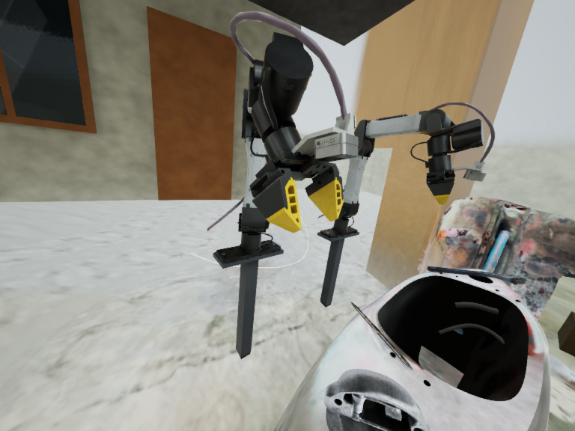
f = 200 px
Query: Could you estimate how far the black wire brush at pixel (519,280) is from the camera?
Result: About 52.8 cm
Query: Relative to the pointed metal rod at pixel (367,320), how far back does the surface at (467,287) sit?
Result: About 25.0 cm
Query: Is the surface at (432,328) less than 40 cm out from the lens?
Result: No
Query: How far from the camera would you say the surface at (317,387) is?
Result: About 28.0 cm
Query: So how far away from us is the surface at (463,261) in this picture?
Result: About 104.7 cm
